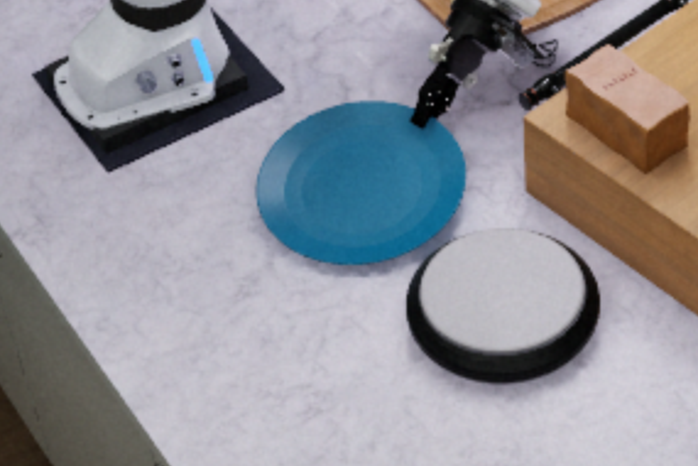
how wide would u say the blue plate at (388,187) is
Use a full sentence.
The width of the blue plate at (388,187) is about 0.26 m.
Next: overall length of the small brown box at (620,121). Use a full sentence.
In the real world, the longest dimension of the small brown box at (620,121) is about 0.16 m.
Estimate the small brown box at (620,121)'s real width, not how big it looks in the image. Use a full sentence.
The estimated width of the small brown box at (620,121) is 0.10 m.
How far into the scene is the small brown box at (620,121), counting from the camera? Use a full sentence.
The estimated depth of the small brown box at (620,121) from the camera is 2.25 m.
